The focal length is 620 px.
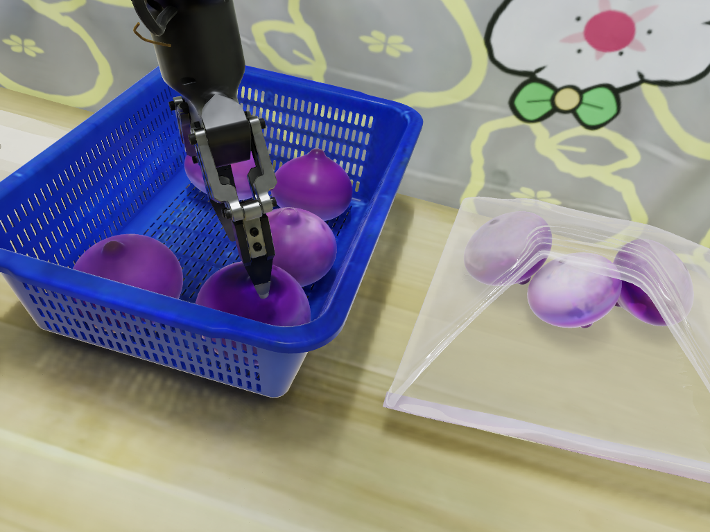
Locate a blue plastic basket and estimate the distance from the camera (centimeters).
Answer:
(383, 167), 62.8 centimeters

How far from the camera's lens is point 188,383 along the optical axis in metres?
0.46

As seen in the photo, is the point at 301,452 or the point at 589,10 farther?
the point at 589,10

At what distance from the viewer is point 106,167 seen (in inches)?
20.86

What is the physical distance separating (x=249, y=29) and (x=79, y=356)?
0.37 metres

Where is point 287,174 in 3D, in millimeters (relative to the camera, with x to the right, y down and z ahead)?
(-63, -86, 583)

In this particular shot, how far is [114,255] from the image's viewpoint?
44.5 cm

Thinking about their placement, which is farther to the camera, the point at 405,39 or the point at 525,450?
the point at 405,39

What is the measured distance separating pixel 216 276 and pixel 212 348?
0.07 m

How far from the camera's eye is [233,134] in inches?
13.57

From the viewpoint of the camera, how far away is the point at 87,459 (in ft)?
1.31

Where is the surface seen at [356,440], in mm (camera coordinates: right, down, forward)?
(1, 123, 439)

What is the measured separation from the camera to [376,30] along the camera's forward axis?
23.81 inches

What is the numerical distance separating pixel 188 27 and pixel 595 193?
46.2cm

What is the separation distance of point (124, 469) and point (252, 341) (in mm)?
131

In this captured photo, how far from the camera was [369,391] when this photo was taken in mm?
474

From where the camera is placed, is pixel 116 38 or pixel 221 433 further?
pixel 116 38

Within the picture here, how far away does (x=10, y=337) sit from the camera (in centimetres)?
46.7
